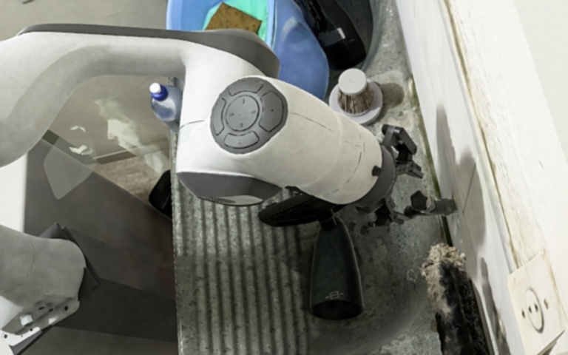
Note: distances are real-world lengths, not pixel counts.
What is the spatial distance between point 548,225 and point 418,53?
580mm

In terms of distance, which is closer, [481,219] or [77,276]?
[481,219]

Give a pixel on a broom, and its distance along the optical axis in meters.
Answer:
(464, 319), 0.594 meters

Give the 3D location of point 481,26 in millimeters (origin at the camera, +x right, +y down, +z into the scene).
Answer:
(164, -125, 469)

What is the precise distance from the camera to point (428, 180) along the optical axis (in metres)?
1.01

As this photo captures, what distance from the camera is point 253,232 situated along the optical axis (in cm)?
114.4

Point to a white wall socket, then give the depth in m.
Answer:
[547, 313], 0.419 m

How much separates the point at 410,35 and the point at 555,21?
2.346ft

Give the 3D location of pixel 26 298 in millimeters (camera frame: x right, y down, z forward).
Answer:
(-462, 217, 1016)

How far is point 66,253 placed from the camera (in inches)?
42.57

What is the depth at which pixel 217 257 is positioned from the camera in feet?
3.61

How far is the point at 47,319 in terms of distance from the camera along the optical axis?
3.559 feet

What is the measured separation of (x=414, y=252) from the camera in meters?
1.12

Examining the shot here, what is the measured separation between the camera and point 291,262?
3.741ft

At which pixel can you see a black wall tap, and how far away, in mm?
(440,208), 798 mm

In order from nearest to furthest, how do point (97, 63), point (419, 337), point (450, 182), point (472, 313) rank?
point (97, 63) → point (472, 313) → point (450, 182) → point (419, 337)

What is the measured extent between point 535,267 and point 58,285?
2.866 ft

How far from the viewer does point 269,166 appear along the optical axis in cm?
48.3

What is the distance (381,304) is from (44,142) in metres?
0.91

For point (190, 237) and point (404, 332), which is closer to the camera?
point (404, 332)

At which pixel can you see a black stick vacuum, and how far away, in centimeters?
[316,13], 114.4 centimeters
